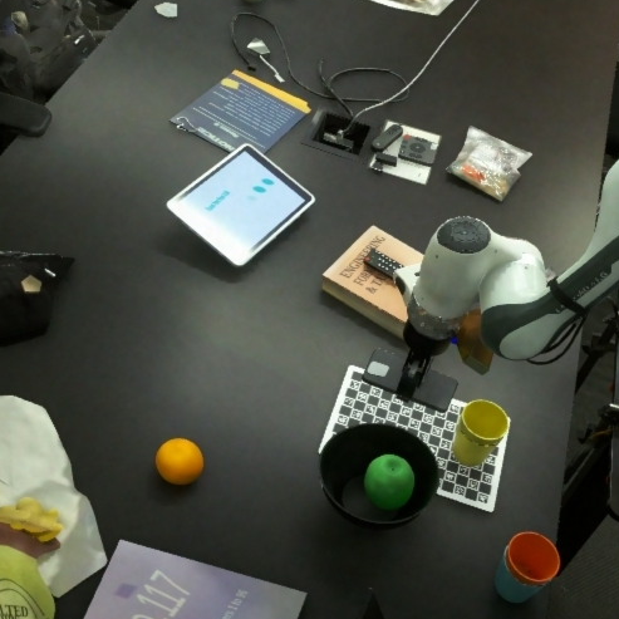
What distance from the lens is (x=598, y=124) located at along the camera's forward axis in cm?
223.5

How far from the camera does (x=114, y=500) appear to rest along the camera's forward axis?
1379mm

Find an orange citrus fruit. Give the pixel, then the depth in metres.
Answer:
[172, 462], 1.380 metres

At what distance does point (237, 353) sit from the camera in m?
1.599

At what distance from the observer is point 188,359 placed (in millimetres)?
1575

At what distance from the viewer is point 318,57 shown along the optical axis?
2.253 metres

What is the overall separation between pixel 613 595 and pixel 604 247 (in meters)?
1.405

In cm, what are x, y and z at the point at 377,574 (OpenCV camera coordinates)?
(10.3, 40.2, 135.7)

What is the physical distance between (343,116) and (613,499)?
3.604 ft

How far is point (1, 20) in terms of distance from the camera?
200.7cm

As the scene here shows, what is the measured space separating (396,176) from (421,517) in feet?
2.747

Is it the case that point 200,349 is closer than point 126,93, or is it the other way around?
point 200,349

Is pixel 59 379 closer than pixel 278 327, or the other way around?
pixel 59 379

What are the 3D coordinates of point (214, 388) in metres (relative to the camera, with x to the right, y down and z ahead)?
(-0.163, 0.136, 1.542)

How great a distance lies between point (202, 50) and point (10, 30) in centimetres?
44.9

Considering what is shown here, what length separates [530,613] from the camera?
1.349 m

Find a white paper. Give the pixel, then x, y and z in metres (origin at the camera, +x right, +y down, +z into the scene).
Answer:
[15, 486], at (-0.444, 0.268, 1.367)

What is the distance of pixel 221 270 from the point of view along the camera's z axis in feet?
5.663

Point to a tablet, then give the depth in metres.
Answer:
(231, 205), 1.768 metres
